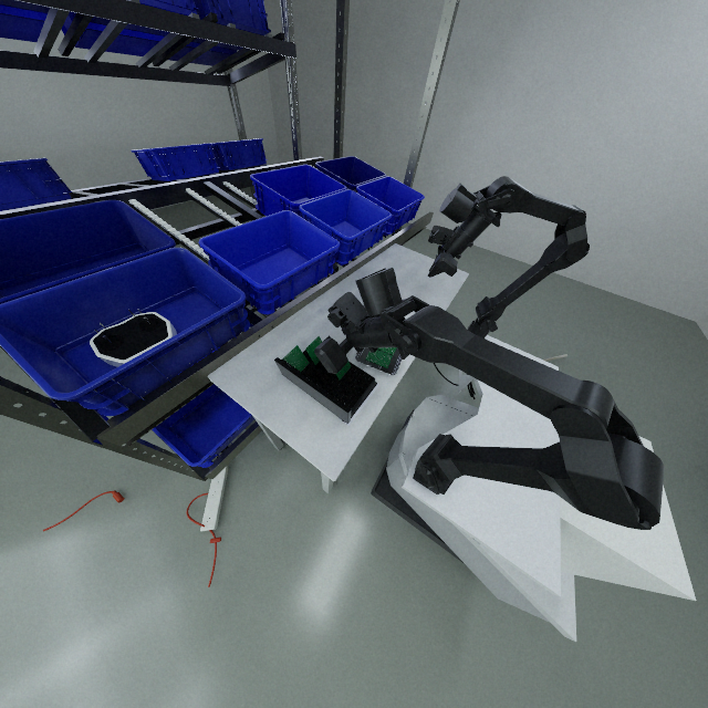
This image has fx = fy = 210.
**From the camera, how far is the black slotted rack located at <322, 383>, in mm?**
646 mm

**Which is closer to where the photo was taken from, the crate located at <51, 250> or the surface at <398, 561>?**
the crate located at <51, 250>

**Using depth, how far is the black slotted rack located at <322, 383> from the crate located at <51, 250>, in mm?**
919 mm

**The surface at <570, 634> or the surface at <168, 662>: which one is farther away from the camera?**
the surface at <168, 662>

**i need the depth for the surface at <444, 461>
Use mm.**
402 mm

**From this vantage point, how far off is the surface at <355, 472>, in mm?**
1294 mm

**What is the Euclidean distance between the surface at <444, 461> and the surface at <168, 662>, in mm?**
1396 mm

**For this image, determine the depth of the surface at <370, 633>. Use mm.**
923 mm

